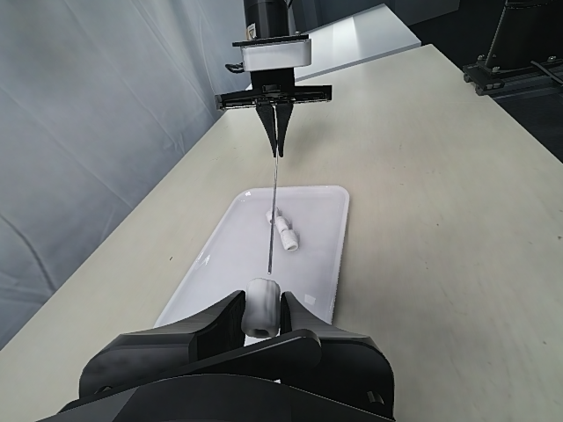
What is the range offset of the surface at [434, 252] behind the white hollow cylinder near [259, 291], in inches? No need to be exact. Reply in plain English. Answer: The additional distance from the camera to the surface at [434, 252], beyond the white hollow cylinder near [259, 291], is 4 in.
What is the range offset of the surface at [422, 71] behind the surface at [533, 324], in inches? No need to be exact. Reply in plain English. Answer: The additional distance from the camera to the surface at [422, 71], beyond the surface at [533, 324], is 15 in.
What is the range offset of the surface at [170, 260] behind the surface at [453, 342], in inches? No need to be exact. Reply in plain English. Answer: The additional distance from the camera to the surface at [170, 260], beyond the surface at [453, 342], is 7 in.
